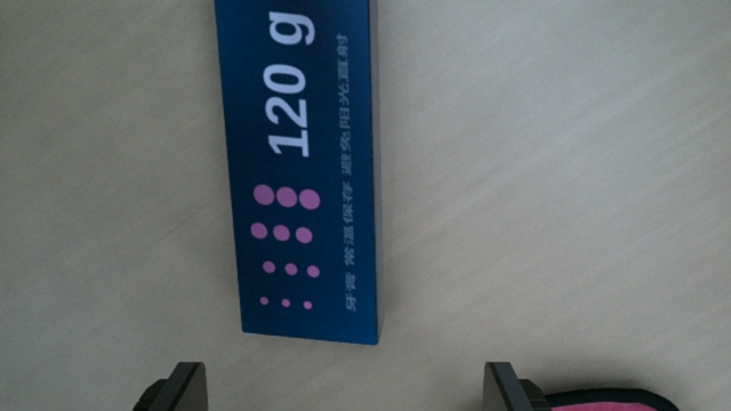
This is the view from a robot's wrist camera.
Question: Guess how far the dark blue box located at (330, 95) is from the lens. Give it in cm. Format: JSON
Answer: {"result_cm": 21}

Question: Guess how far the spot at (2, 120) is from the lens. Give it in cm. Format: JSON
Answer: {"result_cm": 25}

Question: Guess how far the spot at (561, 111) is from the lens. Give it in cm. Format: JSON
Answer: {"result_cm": 24}

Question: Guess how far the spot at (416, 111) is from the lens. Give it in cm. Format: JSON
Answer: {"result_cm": 25}

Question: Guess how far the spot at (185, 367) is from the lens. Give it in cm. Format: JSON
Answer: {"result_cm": 16}

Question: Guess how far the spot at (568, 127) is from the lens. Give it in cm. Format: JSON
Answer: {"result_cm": 25}

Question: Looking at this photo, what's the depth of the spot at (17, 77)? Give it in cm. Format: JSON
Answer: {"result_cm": 25}

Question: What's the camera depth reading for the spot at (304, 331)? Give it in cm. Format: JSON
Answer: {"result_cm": 23}

